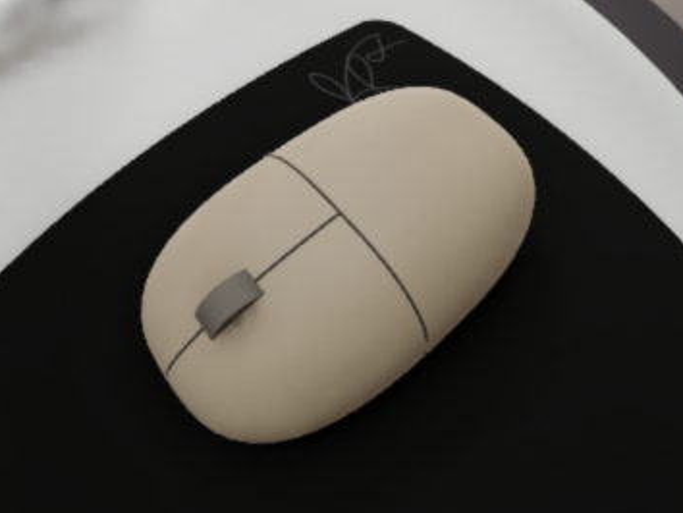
- depth of the beige mouse at <296, 355>: 66 mm
- the spot at <336, 388>-the spot at <446, 380> closer to camera: the spot at <336, 388>
- the spot at <284, 305> depth: 67 mm
- direct distance the spot at <656, 415>–the beige mouse at <296, 355>: 109 mm
- Euclidean distance the spot at <446, 380> to the spot at <384, 384>: 23 mm
- the spot at <118, 303> depth value: 91 mm
- measured distance the spot at <118, 303> to the spot at <284, 305>: 55 mm
- dist the spot at <336, 388> to the spot at <54, 506>: 83 mm
